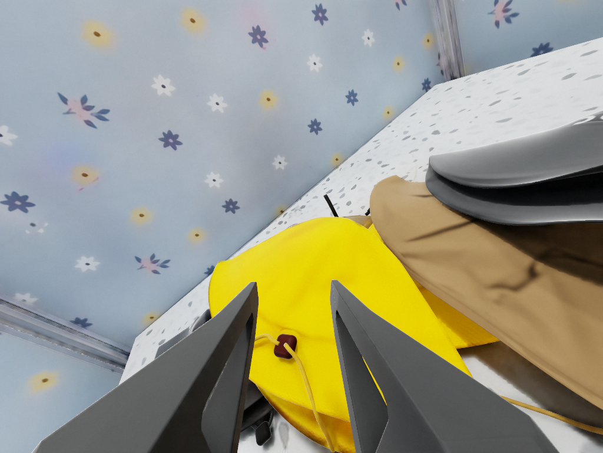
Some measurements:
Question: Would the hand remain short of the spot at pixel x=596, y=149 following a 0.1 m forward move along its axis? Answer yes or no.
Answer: no

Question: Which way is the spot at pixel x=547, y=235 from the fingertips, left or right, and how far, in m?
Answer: right: 0.19 m

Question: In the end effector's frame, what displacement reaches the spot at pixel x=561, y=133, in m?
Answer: right: 0.25 m / up: 0.07 m / forward: 0.12 m

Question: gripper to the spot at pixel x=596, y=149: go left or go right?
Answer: right

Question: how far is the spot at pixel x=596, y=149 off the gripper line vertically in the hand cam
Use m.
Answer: up: 0.06 m

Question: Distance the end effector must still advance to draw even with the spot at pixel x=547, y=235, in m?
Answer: 0.04 m

